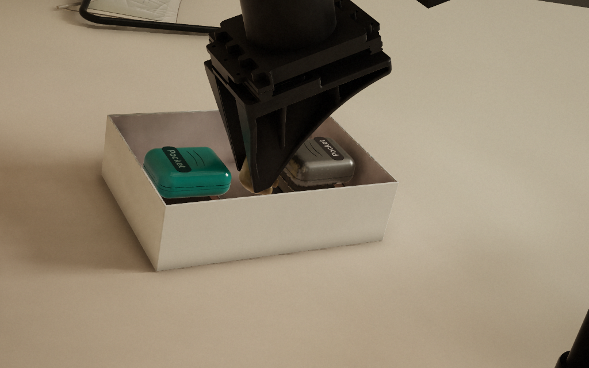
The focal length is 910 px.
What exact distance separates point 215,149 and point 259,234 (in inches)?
4.47

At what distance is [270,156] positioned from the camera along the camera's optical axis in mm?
596

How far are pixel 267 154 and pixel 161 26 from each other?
32.4cm

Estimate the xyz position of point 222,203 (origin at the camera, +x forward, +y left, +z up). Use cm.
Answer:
(54.7, 4.3, -1.2)

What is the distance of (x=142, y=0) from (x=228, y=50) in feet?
1.31

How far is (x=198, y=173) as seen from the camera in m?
0.58

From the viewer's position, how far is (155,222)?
54.5cm

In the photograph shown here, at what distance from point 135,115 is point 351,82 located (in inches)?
5.90

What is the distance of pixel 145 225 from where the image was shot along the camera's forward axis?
560 millimetres

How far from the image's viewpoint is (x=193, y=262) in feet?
1.84

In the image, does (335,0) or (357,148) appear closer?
(335,0)

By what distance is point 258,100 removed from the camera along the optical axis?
541 mm

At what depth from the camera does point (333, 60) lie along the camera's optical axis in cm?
55.4

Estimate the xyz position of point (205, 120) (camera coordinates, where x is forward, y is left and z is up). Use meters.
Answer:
(0.648, 0.063, 0.045)

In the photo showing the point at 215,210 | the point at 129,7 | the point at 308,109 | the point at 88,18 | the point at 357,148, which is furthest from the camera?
the point at 129,7

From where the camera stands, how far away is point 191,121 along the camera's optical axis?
0.64 m

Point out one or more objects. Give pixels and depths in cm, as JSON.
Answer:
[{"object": "teal case", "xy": [179, 180], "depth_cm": 57.2}]

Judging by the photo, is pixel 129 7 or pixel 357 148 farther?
pixel 129 7
